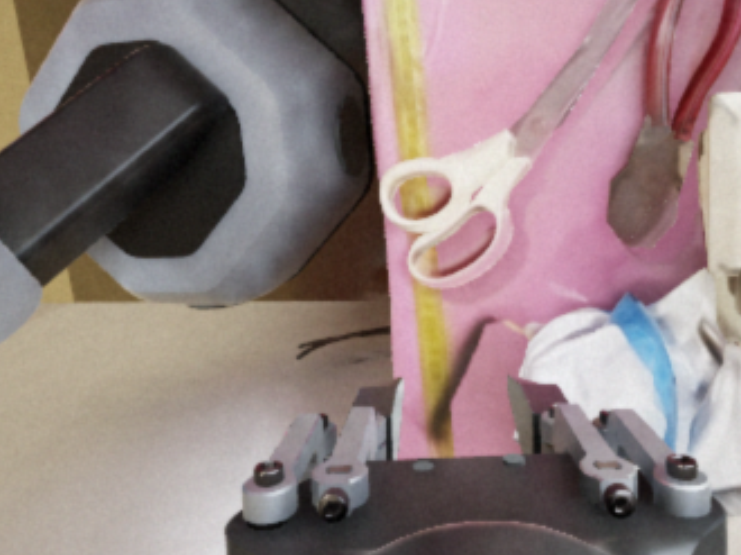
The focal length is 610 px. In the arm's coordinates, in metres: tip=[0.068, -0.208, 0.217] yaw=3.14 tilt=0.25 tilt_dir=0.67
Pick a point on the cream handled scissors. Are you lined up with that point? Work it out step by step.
Cream handled scissors: at (490, 156)
Going straight down, the gripper lands at: (498, 263)
Offset right in the image ≈ -0.004 m
Offset up in the image ≈ 0.069 m
Image right, in the arm's axes = (cos(yaw), sin(yaw)) = (cos(3.14), sin(3.14)) = (-1.000, 0.002)
Image up, in the arm's axes = (-sin(yaw), cos(yaw)) = (-0.002, -1.000)
Move = offset right × image right + offset up × image up = -0.004 × (-1.000, 0.002) + 0.069 × (-0.002, -1.000) = (0.004, -0.069) m
New position = tip + move = (0.068, -0.208) + (0.004, -0.069) = (0.072, -0.277) m
Distance to move = √(0.004² + (-0.069)²) = 0.069 m
Lined up (within 0.02 m)? 0.069 ≥ 0.02, so no
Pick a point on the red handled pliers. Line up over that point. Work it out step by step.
Red handled pliers: at (634, 221)
Going straight down, the gripper lands at: (498, 263)
Offset right in the image ≈ 0.081 m
Offset up in the image ≈ 0.031 m
Image right, in the arm's axes = (cos(yaw), sin(yaw)) = (cos(3.14), sin(3.14)) = (-1.000, 0.002)
Image up, in the arm's axes = (-sin(yaw), cos(yaw)) = (-0.002, -1.000)
Move = offset right × image right + offset up × image up = 0.081 × (-1.000, 0.002) + 0.031 × (-0.002, -1.000) = (-0.081, -0.031) m
New position = tip + move = (0.068, -0.208) + (-0.081, -0.031) = (-0.013, -0.239) m
Distance to move = √((-0.081)² + (-0.031)²) = 0.087 m
Lined up to begin with (within 0.02 m)? 0.087 ≥ 0.02, so no
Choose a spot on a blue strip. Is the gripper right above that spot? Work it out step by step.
Blue strip: at (665, 396)
Going straight down, the gripper lands at: (498, 263)
Offset right in the image ≈ 0.092 m
Offset up in the image ≈ -0.044 m
Image right, in the arm's axes = (cos(yaw), sin(yaw)) = (cos(3.14), sin(3.14)) = (-1.000, 0.002)
Image up, in the arm's axes = (-sin(yaw), cos(yaw)) = (-0.002, -1.000)
Move = offset right × image right + offset up × image up = 0.092 × (-1.000, 0.002) + (-0.044) × (-0.002, -1.000) = (-0.092, 0.044) m
New position = tip + move = (0.068, -0.208) + (-0.092, 0.044) = (-0.024, -0.164) m
Distance to move = √((-0.092)² + 0.044²) = 0.102 m
Lined up (within 0.02 m)? 0.102 ≥ 0.02, so no
